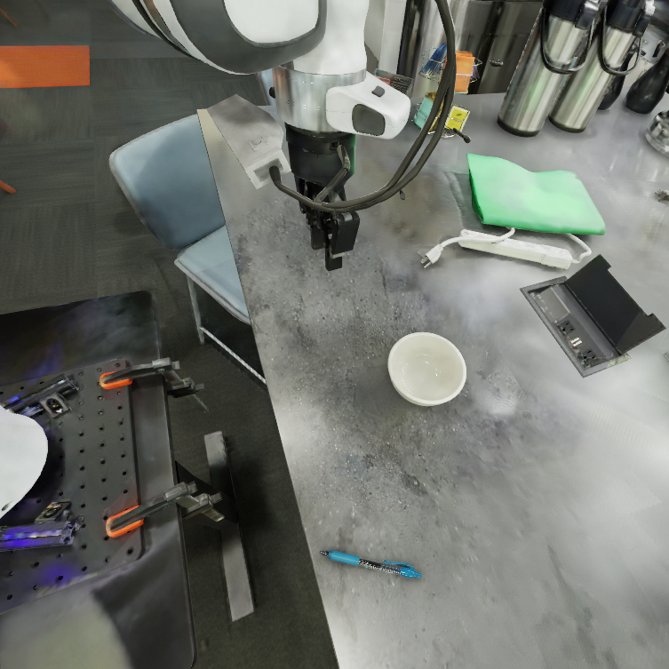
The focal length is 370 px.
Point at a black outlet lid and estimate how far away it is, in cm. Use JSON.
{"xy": [633, 331], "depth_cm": 74.1}
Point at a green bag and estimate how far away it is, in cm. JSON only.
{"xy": [520, 189], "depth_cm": 94.8}
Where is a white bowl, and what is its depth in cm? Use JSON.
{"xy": [426, 377], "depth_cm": 66.0}
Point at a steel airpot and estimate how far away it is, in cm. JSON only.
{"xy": [527, 112], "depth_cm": 109.1}
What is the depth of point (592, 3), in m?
0.870
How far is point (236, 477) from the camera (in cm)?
142.4
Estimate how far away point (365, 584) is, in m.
0.492
